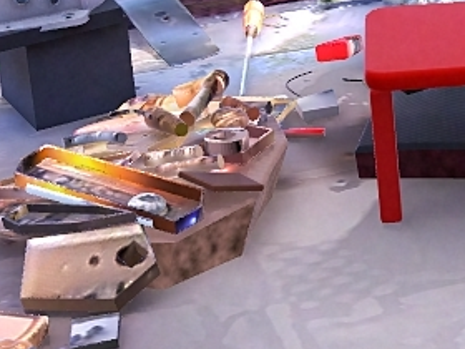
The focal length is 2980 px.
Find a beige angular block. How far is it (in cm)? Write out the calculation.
Location: (67, 283)
Endpoints: (21, 281), (157, 263)
Apparent size = √((157 - 21)² + (281 - 263)²) = 137 px
Actual size ≈ 15.8 cm
Distance from the camera = focal length · actual size / apparent size = 2980 · 15.8 / 137 = 343.7 cm
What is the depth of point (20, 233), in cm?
344.5
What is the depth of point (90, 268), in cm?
338.9
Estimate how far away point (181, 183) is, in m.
3.483
